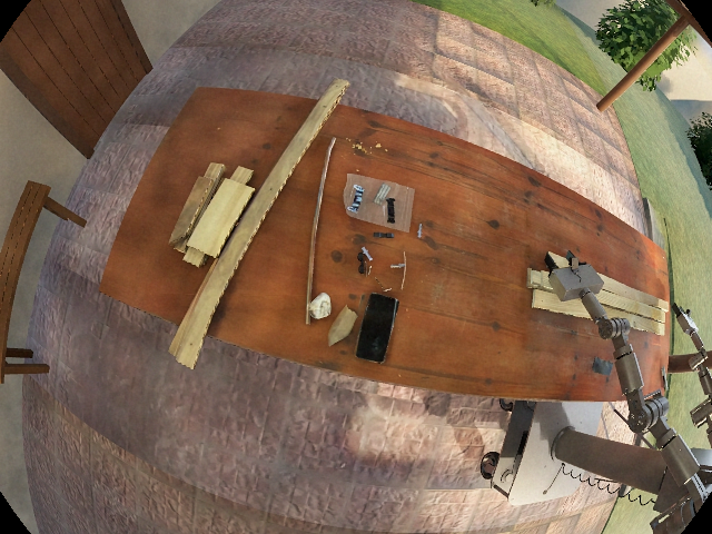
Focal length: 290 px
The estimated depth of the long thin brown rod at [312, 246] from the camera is 675 millimeters.
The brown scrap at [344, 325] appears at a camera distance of 643 millimeters.
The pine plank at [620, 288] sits 766 millimeters from the camera.
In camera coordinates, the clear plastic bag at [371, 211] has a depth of 719 millimeters.
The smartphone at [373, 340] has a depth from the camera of 638 millimeters.
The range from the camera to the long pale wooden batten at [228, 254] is 636 millimeters.
